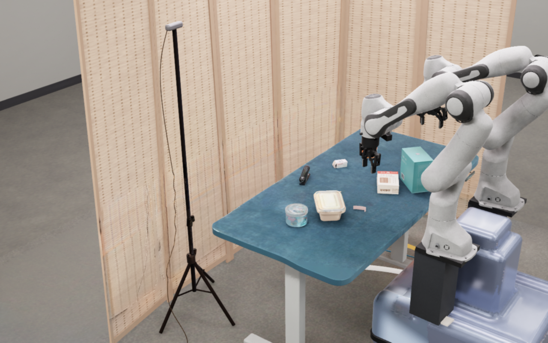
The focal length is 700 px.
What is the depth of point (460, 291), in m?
3.09
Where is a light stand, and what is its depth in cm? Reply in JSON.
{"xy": [192, 265], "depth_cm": 355.2}
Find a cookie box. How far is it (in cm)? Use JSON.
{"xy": [391, 185], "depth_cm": 329.6}
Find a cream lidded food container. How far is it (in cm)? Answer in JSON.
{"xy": [336, 215], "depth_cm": 308.1}
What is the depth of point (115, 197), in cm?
318.8
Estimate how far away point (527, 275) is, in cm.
328.1
